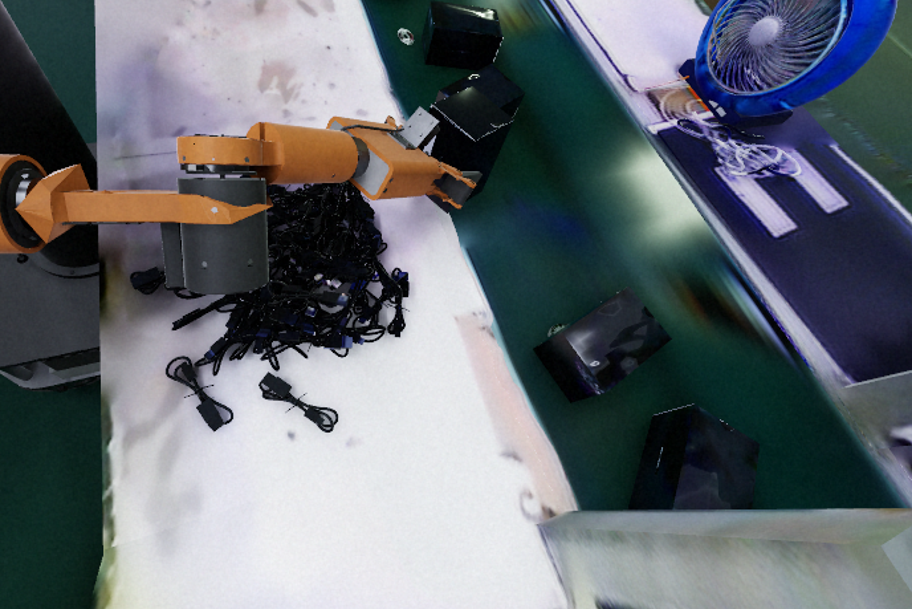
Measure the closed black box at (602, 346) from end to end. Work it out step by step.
Physical size: about 13.2 cm
Edge pixels: (555, 380), (650, 313)
Apparent size = sqrt((650 - 555)^2 + (380 - 313)^2) = 116 px
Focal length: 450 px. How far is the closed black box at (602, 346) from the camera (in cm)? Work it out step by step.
Depth = focal length * physical size / apparent size = 450 * 13.2 / 116 = 51.2 cm
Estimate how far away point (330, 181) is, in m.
0.37
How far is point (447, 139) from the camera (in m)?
0.51
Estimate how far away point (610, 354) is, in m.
0.48
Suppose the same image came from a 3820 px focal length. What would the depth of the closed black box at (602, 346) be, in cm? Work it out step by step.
Depth = focal length * physical size / apparent size = 3820 * 13.2 / 116 = 434.7 cm
